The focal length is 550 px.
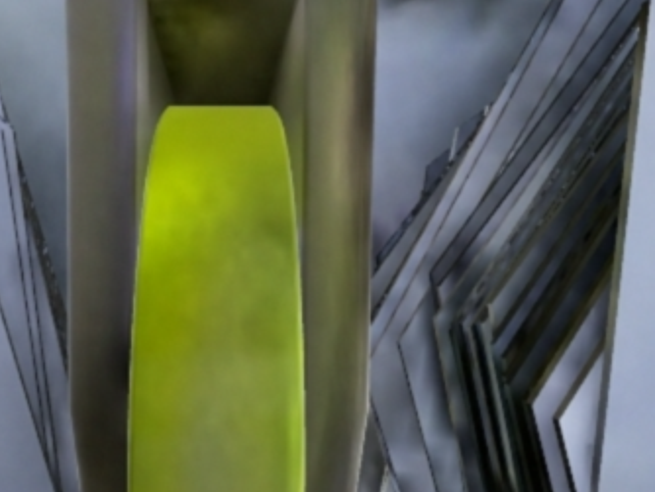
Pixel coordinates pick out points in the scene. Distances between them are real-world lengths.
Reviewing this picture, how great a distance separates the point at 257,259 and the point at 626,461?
0.08 metres

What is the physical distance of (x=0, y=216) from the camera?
146mm

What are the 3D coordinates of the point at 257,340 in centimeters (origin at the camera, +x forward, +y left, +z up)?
(6.7, 0.9, -1.2)

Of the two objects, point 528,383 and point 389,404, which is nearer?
point 528,383

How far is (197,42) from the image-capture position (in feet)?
0.46

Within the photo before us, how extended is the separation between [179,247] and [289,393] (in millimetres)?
23

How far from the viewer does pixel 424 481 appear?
162mm

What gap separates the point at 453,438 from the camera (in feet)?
0.53

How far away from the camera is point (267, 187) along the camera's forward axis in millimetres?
79

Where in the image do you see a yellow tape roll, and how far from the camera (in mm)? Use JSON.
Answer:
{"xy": [232, 430], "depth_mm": 64}

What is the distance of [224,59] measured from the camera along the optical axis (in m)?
0.15

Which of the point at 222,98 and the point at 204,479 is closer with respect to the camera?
the point at 204,479

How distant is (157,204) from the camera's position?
0.242 ft

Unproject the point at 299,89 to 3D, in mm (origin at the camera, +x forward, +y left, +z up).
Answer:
(116, 7, 31)

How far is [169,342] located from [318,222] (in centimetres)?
4.9

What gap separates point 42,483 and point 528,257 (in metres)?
0.14

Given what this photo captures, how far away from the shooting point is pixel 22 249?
149mm
